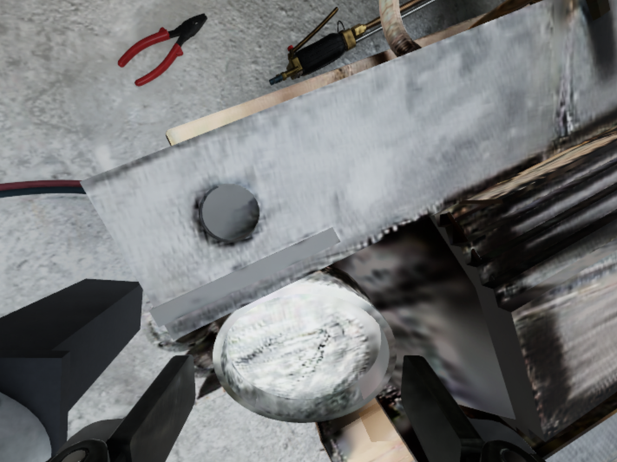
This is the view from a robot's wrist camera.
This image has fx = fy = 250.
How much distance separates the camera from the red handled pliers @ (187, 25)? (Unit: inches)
Roughly 20.9 in
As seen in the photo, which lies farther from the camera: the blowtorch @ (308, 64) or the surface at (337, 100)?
The blowtorch @ (308, 64)
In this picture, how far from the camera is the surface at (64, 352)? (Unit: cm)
Roughly 23.3 cm
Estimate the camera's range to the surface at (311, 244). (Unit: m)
Roughly 0.065 m
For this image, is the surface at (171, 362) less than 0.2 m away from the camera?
Yep
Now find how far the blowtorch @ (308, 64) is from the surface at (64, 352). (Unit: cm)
Roughly 63.1 cm
